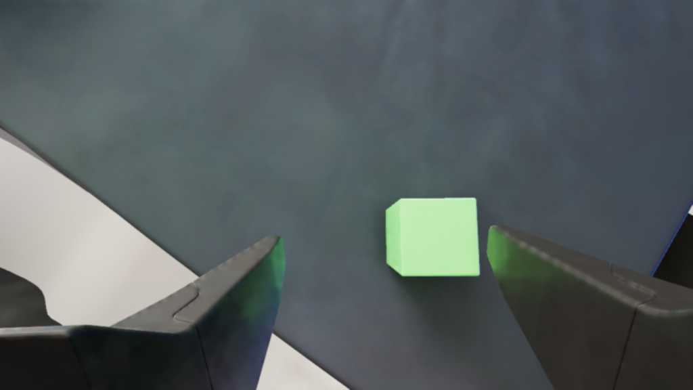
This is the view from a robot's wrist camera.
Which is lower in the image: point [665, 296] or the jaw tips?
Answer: point [665, 296]
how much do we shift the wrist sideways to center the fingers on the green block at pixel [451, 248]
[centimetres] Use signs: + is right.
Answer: 2.7
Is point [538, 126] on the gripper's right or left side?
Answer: right
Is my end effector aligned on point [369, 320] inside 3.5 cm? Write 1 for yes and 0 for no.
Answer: 0
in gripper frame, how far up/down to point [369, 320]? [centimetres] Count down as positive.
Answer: 7.3
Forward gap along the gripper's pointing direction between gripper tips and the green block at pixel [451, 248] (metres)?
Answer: 0.018
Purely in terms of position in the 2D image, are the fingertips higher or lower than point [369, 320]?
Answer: higher
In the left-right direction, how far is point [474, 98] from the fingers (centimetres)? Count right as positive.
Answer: 5.8
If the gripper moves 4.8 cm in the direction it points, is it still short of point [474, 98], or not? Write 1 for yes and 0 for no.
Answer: 1
